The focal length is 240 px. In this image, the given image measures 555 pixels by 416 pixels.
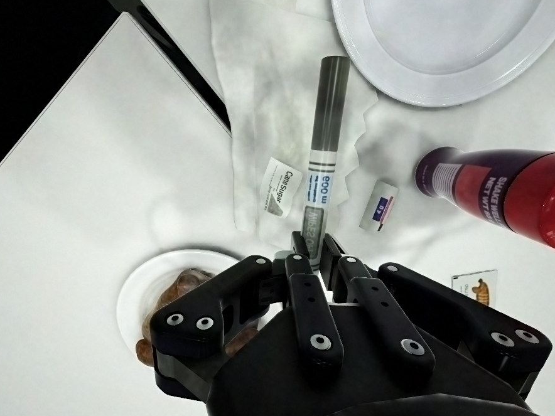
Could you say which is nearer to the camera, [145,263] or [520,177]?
[520,177]

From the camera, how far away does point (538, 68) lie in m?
0.213

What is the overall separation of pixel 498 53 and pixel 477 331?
0.232 m

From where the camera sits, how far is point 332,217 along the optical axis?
0.793ft

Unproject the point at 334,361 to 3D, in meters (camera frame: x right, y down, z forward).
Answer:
(0.015, 0.039, 0.061)

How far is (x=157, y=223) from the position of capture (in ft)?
0.815

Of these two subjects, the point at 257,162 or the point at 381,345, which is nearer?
the point at 381,345

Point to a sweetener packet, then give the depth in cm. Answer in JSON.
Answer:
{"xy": [280, 192], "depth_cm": 23.3}

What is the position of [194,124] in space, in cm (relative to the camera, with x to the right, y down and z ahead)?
(-7.6, -7.5, 22.2)

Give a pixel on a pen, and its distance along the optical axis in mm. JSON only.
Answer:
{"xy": [317, 219], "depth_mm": 147}

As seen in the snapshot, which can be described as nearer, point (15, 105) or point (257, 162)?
point (257, 162)

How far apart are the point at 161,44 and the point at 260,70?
32.6 cm

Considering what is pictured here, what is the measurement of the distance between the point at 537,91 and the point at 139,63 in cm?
34.2

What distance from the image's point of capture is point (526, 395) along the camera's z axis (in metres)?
0.081

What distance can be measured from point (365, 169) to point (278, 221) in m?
0.098

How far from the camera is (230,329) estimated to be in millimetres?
99

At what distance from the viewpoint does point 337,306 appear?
0.091 metres

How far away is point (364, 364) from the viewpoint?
6.8 cm

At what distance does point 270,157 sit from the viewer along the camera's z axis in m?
0.229
